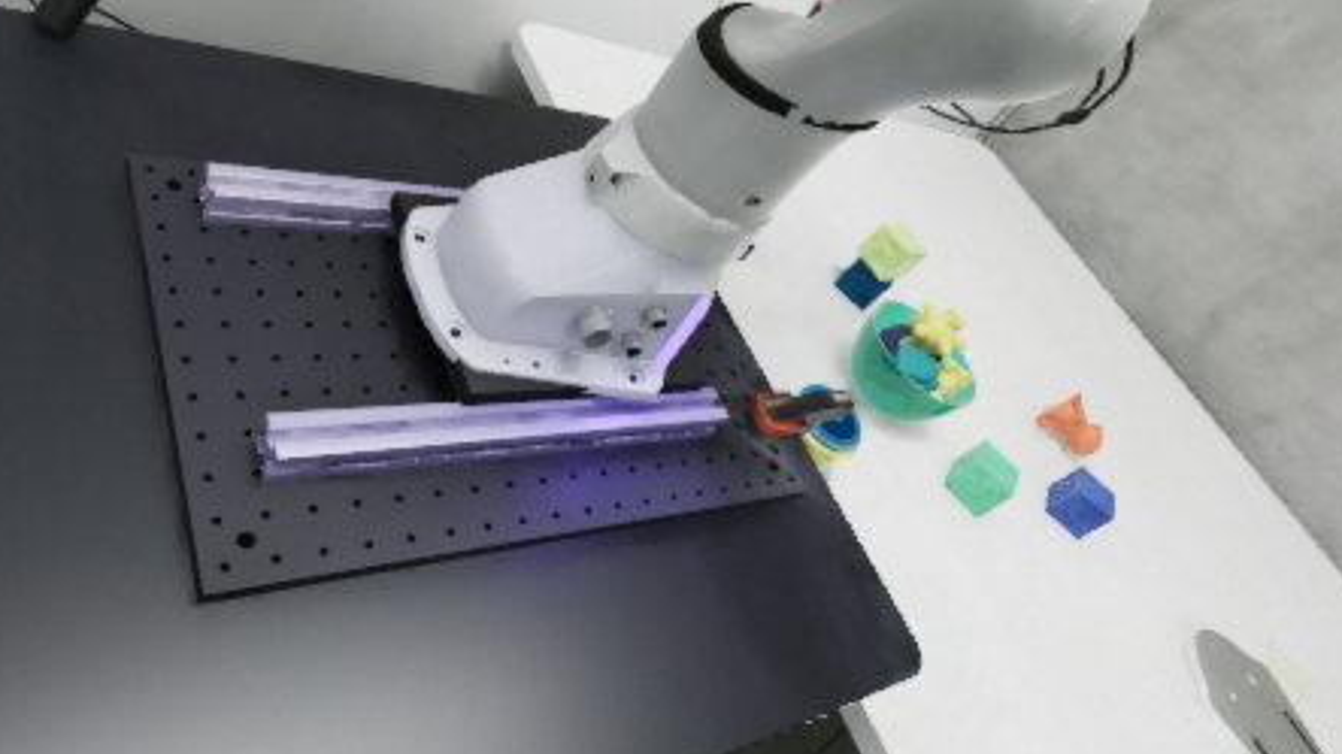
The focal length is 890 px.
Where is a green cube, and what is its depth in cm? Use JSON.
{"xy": [998, 482], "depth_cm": 99.3}
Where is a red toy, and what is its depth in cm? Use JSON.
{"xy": [1064, 425], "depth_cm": 121.9}
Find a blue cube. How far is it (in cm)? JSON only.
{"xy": [1070, 507], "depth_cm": 109.1}
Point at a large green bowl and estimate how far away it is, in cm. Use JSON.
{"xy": [864, 373], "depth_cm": 101.8}
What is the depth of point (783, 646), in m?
0.612
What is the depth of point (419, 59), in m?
1.220
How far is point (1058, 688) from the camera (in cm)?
90.7
